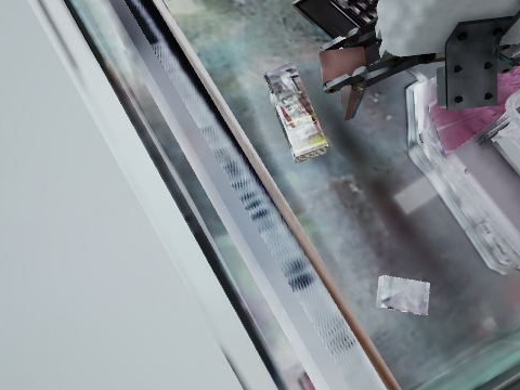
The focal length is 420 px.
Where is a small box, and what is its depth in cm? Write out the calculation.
Location: (391, 294)
Opposite edges: (377, 290), (428, 299)
Apparent size = sqrt((428 - 377)^2 + (299 - 290)^2) = 52 px
Real size: about 5.1 cm
Distance = focal length * real size / apparent size = 420 * 5.1 / 52 = 41.2 cm
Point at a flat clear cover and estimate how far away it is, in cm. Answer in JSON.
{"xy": [494, 213], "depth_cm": 45.0}
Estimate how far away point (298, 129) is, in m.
0.473
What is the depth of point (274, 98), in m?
0.484
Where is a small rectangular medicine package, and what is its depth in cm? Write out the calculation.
Location: (287, 93)
Opposite edges: (278, 102), (305, 91)
Apparent size = sqrt((305 - 278)^2 + (102 - 91)^2) = 29 px
Real size: about 3.4 cm
Distance = focal length * real size / apparent size = 420 * 3.4 / 29 = 49.2 cm
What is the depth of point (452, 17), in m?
0.205
